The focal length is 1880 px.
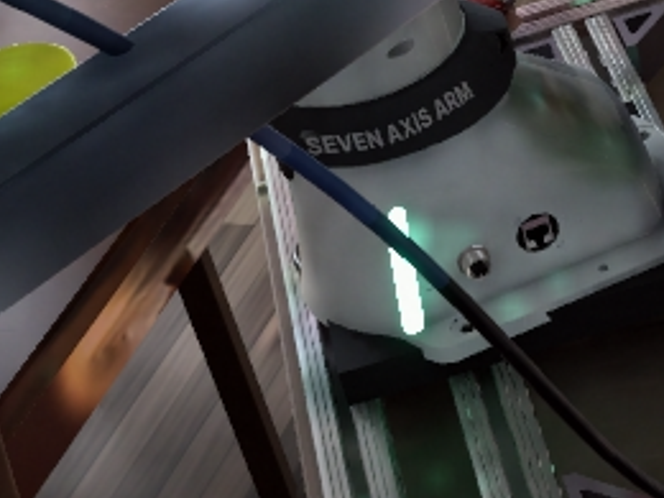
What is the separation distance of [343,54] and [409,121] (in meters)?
0.506

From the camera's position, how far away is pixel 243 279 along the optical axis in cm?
250.3

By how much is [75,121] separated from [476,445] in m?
0.581

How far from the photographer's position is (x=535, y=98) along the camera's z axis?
96.1cm

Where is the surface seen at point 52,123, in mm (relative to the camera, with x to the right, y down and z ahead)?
(-57, -25, 386)

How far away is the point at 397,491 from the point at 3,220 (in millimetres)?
578

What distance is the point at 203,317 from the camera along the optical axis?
1.965 meters

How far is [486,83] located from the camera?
93.9 cm

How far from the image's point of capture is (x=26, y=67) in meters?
1.422

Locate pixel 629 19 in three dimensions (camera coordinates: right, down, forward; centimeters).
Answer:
(19.2, -14.9, 120.9)

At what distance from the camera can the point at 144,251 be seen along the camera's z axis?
1.290 meters

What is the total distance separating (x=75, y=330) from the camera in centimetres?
122.1

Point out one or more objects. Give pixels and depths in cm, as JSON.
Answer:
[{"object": "chair", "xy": [236, 363], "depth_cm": 200.1}]

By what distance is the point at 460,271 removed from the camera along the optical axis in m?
0.965
